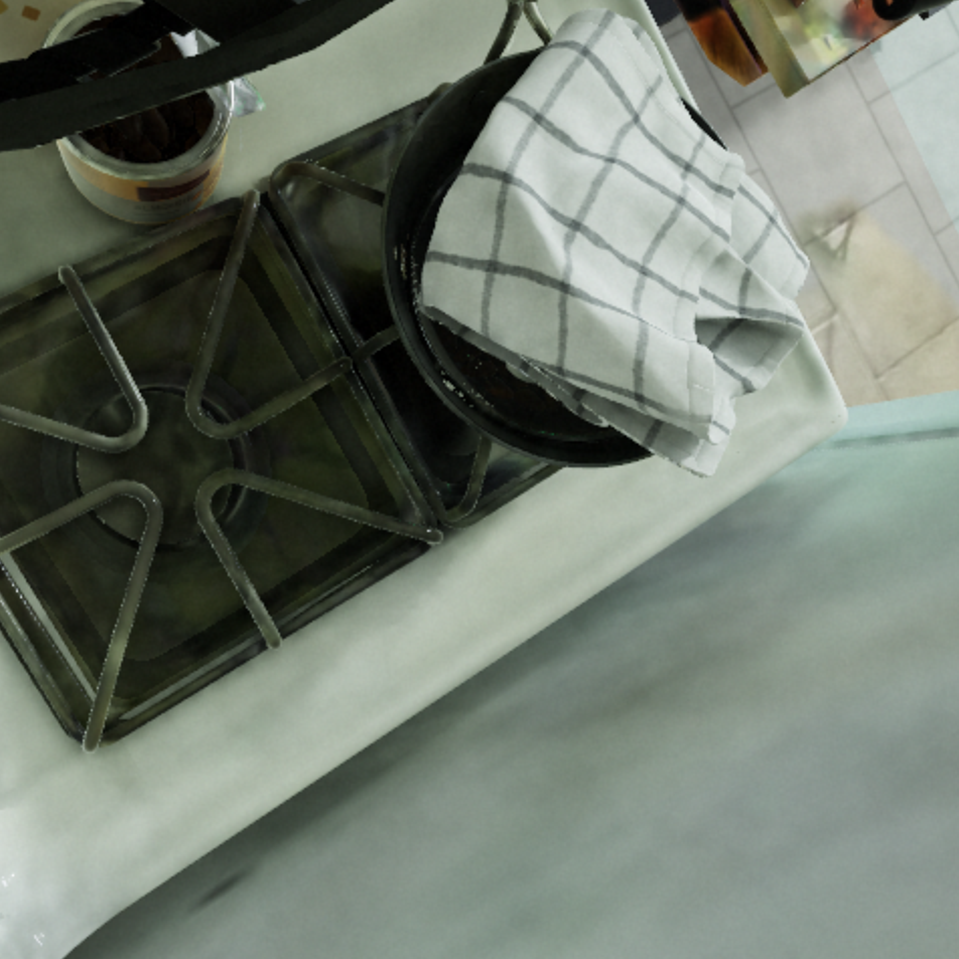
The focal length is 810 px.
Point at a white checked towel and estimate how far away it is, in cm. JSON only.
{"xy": [538, 275], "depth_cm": 33.9}
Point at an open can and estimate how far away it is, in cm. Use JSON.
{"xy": [182, 184], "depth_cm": 38.3}
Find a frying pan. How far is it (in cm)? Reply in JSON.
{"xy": [424, 154], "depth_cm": 39.4}
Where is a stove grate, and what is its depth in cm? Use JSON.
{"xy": [206, 518], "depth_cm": 39.0}
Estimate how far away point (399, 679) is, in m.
0.437
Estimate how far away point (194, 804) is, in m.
0.410
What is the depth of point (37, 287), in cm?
40.6
